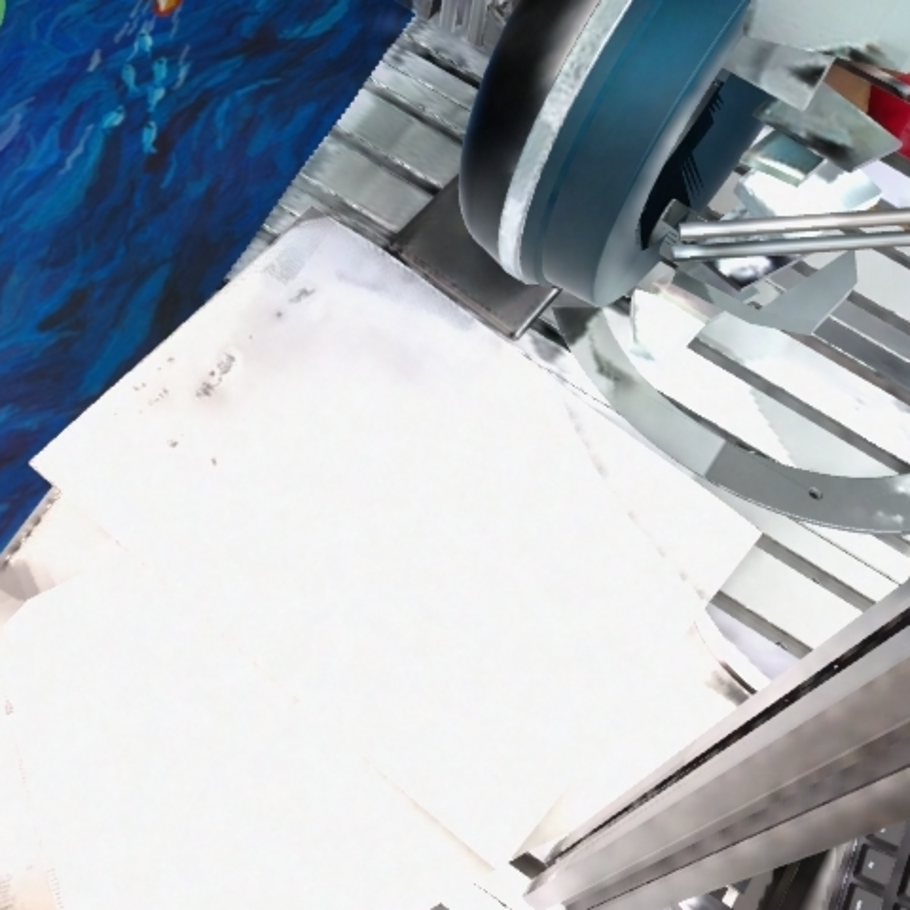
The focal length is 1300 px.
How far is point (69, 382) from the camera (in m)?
0.66
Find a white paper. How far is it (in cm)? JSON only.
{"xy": [344, 495], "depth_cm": 63.7}
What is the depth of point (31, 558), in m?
0.62
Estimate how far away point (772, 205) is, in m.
0.60
